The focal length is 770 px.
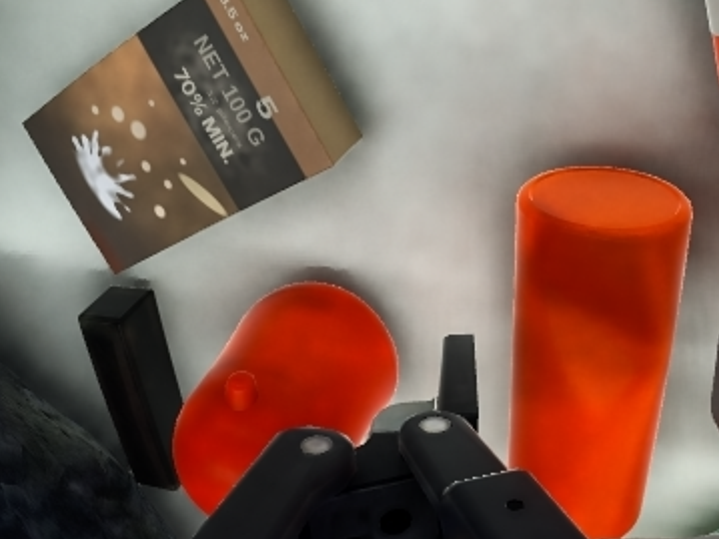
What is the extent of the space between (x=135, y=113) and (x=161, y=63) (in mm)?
15

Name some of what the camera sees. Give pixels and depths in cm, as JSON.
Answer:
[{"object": "red squeeze bottle", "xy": [589, 229], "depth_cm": 13.5}, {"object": "small black bar", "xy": [151, 411], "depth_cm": 22.4}, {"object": "small card box", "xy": [209, 147], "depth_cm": 17.0}]

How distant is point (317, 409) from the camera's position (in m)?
0.168

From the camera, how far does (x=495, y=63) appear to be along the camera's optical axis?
16.0 cm

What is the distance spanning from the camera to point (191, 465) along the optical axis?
16.3 cm

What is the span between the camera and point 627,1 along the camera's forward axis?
144 mm

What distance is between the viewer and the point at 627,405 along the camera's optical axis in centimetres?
15.1

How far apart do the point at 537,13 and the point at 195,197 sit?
8.8 cm

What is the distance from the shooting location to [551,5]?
0.493 ft

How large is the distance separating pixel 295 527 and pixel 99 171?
0.385 ft

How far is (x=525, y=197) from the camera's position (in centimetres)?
14.9

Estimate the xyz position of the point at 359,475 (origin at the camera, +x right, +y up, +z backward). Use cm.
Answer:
(0.0, -3.2, -11.6)

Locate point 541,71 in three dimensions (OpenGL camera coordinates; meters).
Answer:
(0.039, 0.043, -0.158)

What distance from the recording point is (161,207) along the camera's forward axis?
0.600ft

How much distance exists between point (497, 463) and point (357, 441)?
0.256 feet
